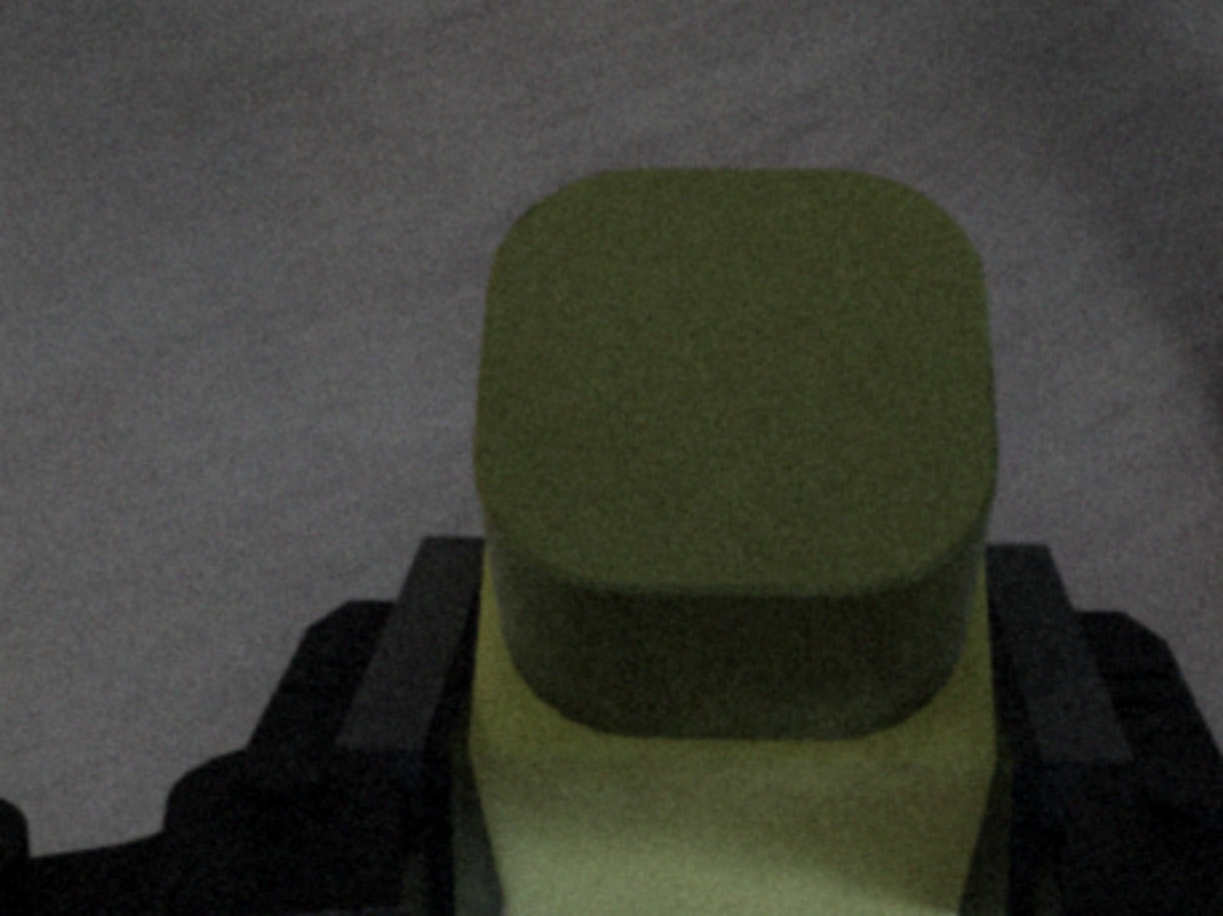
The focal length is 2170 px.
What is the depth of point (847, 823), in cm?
13.2
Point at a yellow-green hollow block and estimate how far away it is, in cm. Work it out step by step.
Position in the image: (773, 460)
Edge pixels: (483, 568), (985, 572)
Apparent span = √((985 − 483)² + (572 − 568)²) = 502 px
Actual span ≈ 2.7 cm
Distance from the camera = focal length × actual span / apparent span = 2170 × 2.7 / 502 = 11.7 cm
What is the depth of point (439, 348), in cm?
23.1
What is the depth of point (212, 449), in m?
0.224
